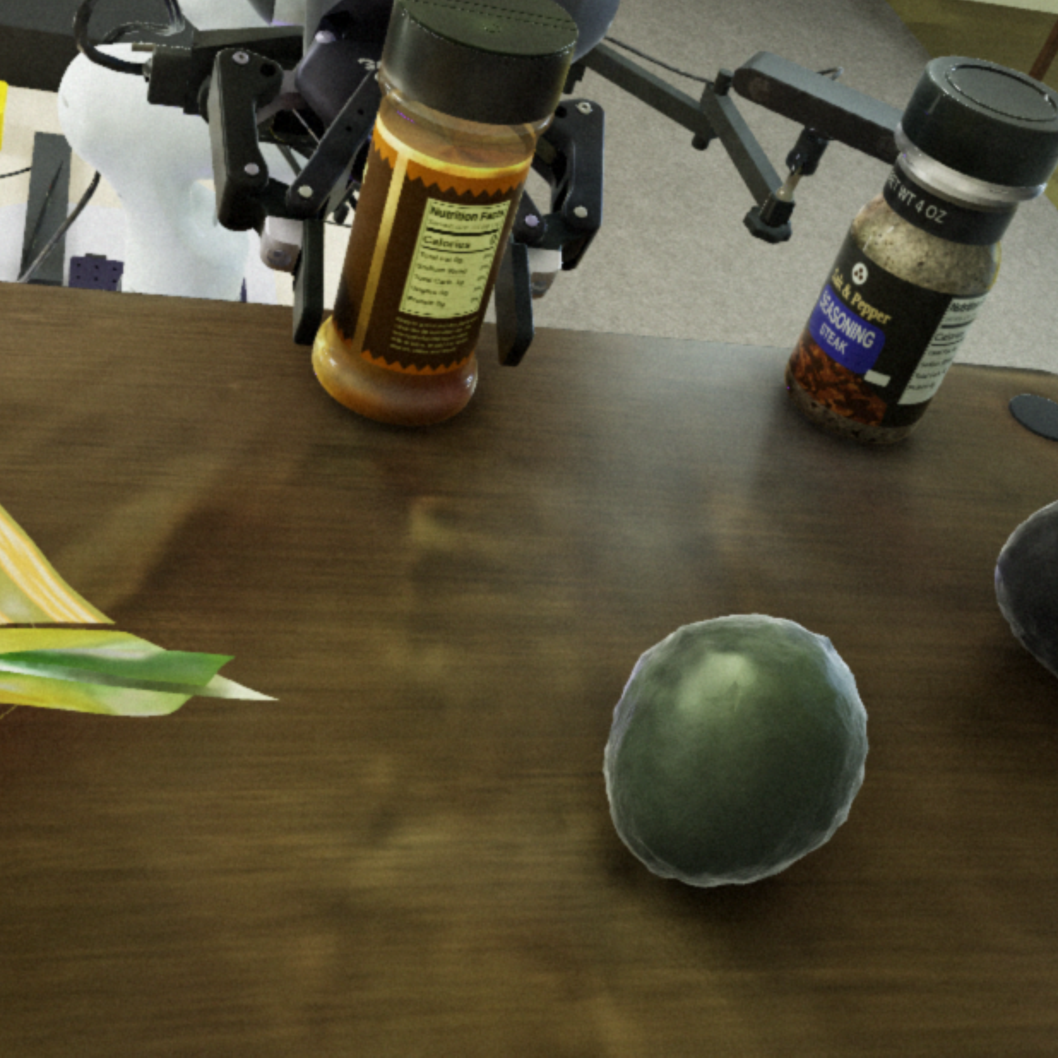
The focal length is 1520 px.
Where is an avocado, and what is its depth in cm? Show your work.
Position in the image: (757, 731)
Endpoints: (722, 616), (748, 883)
Apparent size = √((748 - 722)² + (883 - 616)²) = 268 px
Real size ≈ 6.3 cm
Depth = focal length × real size / apparent size = 1520 × 6.3 / 268 = 35.7 cm
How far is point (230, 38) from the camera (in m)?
0.62
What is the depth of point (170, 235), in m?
1.32
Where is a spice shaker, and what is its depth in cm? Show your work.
Position in the image: (382, 314)
Endpoints: (349, 235), (497, 274)
Apparent size = √((497 - 349)² + (274 - 235)²) = 153 px
Real size ≈ 4.9 cm
Depth = focal length × real size / apparent size = 1520 × 4.9 / 153 = 48.7 cm
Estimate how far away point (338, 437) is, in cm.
49.7
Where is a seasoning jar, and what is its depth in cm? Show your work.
Position in the image: (885, 298)
Endpoints: (835, 257), (973, 323)
Apparent size = √((973 - 835)² + (323 - 257)²) = 153 px
Real size ≈ 5.2 cm
Depth = focal length × real size / apparent size = 1520 × 5.2 / 153 = 51.7 cm
